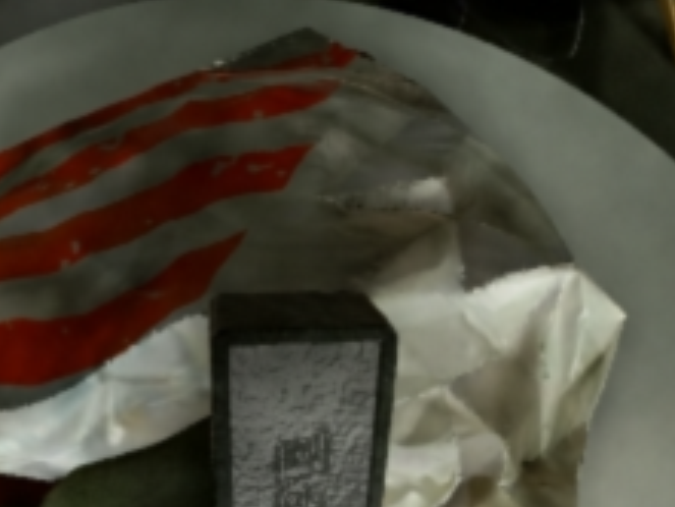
Tell me how far it is between the dark grey rectangular block @ (x=328, y=358) and the spot at pixel (x=392, y=374). In cm, please. Just the number.
1.8
Tell me how far it is between the spot at pixel (x=80, y=203) and the spot at pixel (x=536, y=270). In cm, please. Just the number.
17.0
Tell me how far it is between the spot at pixel (x=432, y=294) and the spot at pixel (x=10, y=215). In cm, please. Just the number.
17.6
Tell me how far it is between the spot at pixel (x=300, y=35) and the spot at pixel (x=426, y=1). In cm, please. Just the number.
155.8
From this vantage point, how far off is the spot at pixel (x=392, y=374) (cm)? Just the number.
15.9
Pick the farther one: the spot at pixel (x=536, y=270) or the dark grey rectangular block @ (x=328, y=358).
spot at pixel (x=536, y=270)
Depth estimate for the spot at pixel (x=300, y=35), please. In cm, please. Just the number.
35.6
please estimate depth for the spot at pixel (x=10, y=215)
In cm, please. Just the number.
23.6
